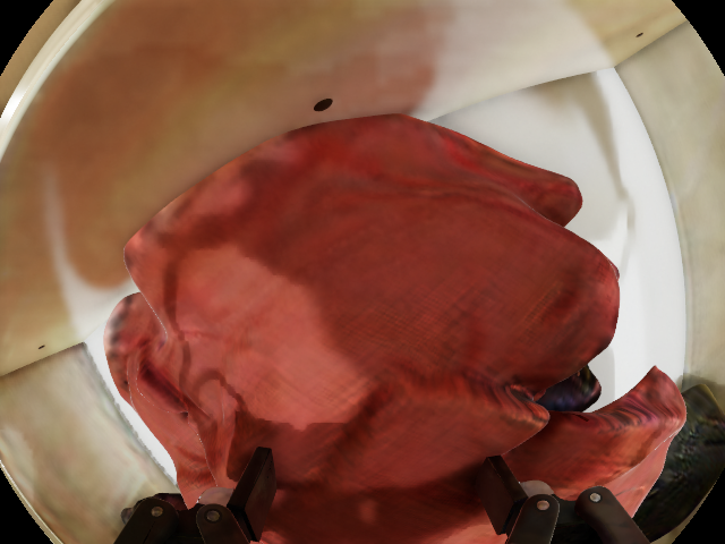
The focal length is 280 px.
distance the point at <537, 342> and the point at <482, 482>
Answer in inches. Answer in JSON.
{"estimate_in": 2.4}
Can you tell how far the point at <482, 482> is from the camera? Answer in inches. Answer in JSON.
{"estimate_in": 3.4}
Depth to the point at <537, 342>, please. Answer in inches. Answer in JSON.
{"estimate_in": 3.7}
Based on this photo, what's the distance between the point at <378, 503> and the point at <156, 249>? Answer in inches. Answer in JSON.
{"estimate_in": 5.3}
How far apart are the point at <532, 263> and the point at <532, 153> in real space, point to point? Answer in inches. Answer in JSON.
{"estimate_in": 4.0}
Estimate the camera's range to the point at <532, 263>. Answer in inches. Answer in JSON.
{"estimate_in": 3.9}
what depth is the point at <378, 503> at
Answer in inches. Answer in JSON.
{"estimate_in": 3.4}
What's the distance from my viewpoint to the point at <156, 249>? Answer in inches. Answer in JSON.
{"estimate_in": 3.7}
